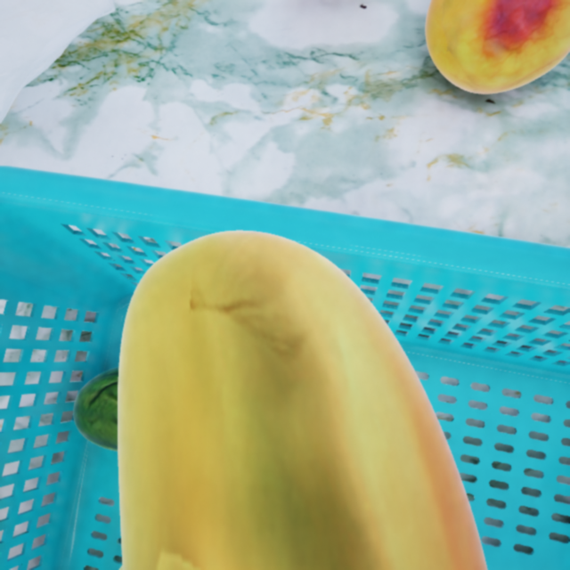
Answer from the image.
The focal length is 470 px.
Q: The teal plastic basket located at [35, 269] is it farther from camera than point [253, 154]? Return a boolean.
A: False
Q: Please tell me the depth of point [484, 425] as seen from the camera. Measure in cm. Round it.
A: 23 centimeters.
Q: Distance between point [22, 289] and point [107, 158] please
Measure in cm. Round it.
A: 11 centimeters.
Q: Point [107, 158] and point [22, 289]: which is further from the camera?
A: Point [107, 158].
